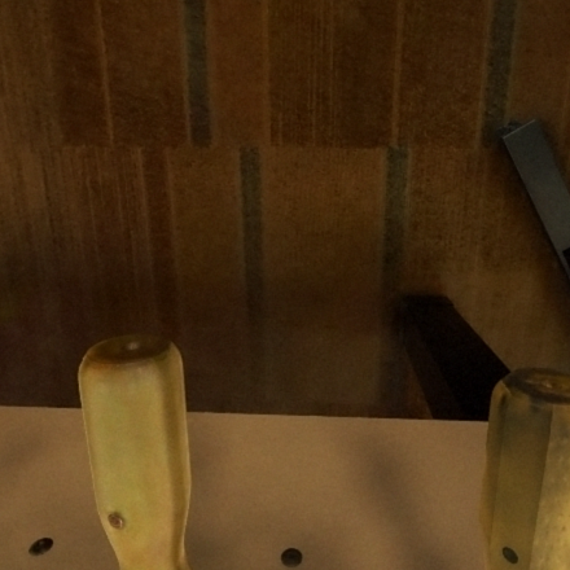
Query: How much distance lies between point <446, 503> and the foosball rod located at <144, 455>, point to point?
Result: 26.5 centimetres
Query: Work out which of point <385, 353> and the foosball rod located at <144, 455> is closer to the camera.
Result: The foosball rod located at <144, 455>
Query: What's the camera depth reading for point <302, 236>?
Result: 95.8 centimetres
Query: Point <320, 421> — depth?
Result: 43.5 centimetres
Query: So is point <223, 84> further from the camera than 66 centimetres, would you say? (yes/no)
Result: Yes
